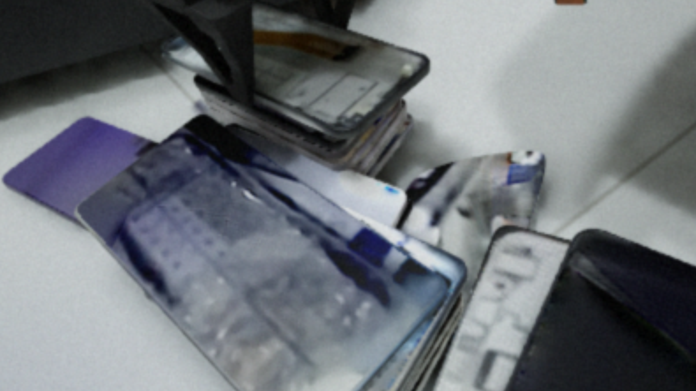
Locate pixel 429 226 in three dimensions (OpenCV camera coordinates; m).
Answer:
(0.043, 0.016, 0.314)

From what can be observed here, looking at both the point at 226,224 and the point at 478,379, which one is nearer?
the point at 478,379

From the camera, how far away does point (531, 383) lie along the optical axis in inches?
6.45

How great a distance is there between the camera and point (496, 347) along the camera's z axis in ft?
0.589

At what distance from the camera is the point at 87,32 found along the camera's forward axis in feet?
1.414

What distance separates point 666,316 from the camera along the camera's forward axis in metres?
0.171

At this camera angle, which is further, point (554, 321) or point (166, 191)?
point (166, 191)

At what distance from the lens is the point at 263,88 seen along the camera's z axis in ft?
1.085

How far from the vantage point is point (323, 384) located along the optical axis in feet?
0.748

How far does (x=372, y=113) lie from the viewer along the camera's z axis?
0.299 m

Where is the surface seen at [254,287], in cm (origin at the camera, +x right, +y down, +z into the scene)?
(-4.0, 4.0, 26.2)

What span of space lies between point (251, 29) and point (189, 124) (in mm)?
82

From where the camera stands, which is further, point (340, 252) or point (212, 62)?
point (212, 62)

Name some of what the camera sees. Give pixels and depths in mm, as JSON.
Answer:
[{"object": "wrapped screen", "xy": [270, 293], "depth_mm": 258}]

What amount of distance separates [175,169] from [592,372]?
23.1 centimetres

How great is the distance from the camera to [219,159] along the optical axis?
12.46 inches

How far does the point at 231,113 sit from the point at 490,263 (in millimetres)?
230

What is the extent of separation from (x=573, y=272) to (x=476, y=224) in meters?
0.124
